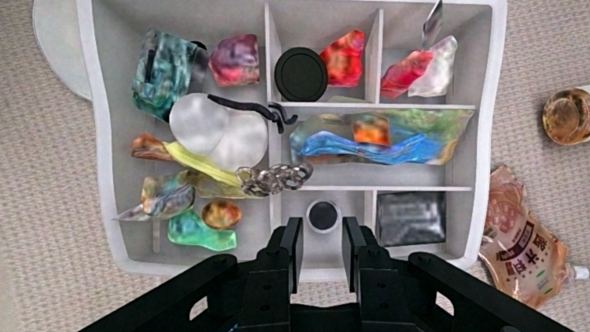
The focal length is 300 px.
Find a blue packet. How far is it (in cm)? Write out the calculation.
Position in the image: (391, 132)
Edges: (289, 136), (462, 136)
Apparent size = 462 - 289 = 173 px
Physical size ≈ 10.3 cm
Depth = focal length · physical size / apparent size = 300 · 10.3 / 173 = 17.9 cm
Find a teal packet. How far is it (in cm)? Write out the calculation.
Position in the image: (171, 74)
Edges: (159, 118), (179, 38)
Apparent size = √((179 - 159)² + (118 - 38)²) = 82 px
Physical size ≈ 4.5 cm
Depth = focal length · physical size / apparent size = 300 · 4.5 / 82 = 16.5 cm
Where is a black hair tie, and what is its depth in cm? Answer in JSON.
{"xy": [224, 102], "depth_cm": 14.4}
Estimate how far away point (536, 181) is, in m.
0.402
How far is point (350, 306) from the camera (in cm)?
8.8
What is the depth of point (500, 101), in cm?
39.9
